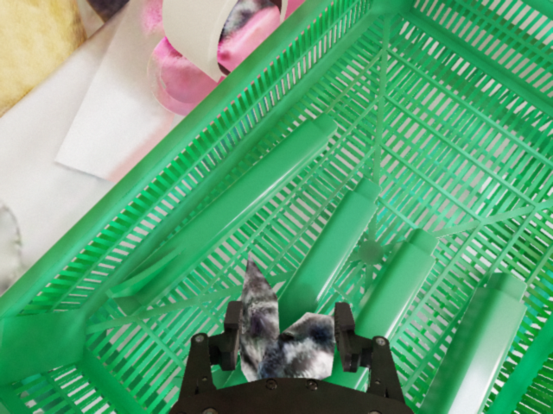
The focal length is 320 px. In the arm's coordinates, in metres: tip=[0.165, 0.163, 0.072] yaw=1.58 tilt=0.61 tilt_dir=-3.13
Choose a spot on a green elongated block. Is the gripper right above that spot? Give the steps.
Green elongated block: pixel (483, 323)
Where the gripper would land: (287, 315)
Gap right in the picture ~ 0.118 m
Gap up in the picture ~ -0.003 m
Picture right, in the arm's axes = (cos(yaw), sin(yaw)) = (cos(1.58), sin(1.58)) = (-0.009, 1.000)
Picture up, in the arm's axes = (-sin(yaw), cos(yaw)) = (-1.000, -0.009)
Move = gap right * picture right + gap up * picture up = 0.118 * (-0.009, 1.000) + (-0.003) * (-1.000, -0.009) = (0.002, 0.118) m
New position = tip + move = (0.165, 0.163) + (0.002, 0.118) = (0.167, 0.281) m
Length of the move = sqrt(0.002**2 + 0.118**2) = 0.118 m
Lined up (within 0.02 m)? 0.118 >= 0.02, so no
